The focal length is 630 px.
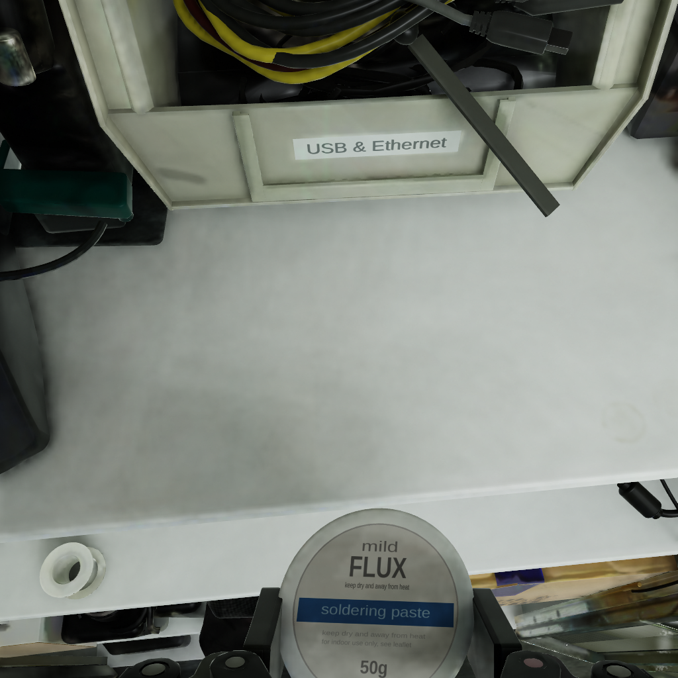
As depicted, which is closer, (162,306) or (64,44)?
(64,44)

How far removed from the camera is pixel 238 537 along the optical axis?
563 mm

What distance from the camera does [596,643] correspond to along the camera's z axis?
1186 millimetres

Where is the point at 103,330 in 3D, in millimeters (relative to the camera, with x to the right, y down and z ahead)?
(-111, -4, 300)

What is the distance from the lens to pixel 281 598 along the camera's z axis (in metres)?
0.185

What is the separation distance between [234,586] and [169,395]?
0.321 metres

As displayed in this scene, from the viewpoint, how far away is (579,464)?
26.6 cm

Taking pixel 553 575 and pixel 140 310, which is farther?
pixel 553 575

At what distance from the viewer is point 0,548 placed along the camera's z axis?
56.3 centimetres

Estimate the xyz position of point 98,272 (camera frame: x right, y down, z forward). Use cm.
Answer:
(-11.9, -3.3, 31.5)

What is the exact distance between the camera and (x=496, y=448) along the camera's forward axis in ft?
0.885

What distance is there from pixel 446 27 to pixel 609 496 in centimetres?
45.8

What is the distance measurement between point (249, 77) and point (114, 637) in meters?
0.746

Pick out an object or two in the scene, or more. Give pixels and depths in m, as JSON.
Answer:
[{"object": "black cylinder", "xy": [639, 503], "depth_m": 0.496}, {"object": "dark grey cable splitter", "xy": [514, 24], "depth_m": 0.203}]

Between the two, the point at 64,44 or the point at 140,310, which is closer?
the point at 64,44

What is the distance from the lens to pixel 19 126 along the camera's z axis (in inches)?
10.71

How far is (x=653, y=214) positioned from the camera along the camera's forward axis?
0.323m

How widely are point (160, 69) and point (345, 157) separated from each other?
3.21 inches
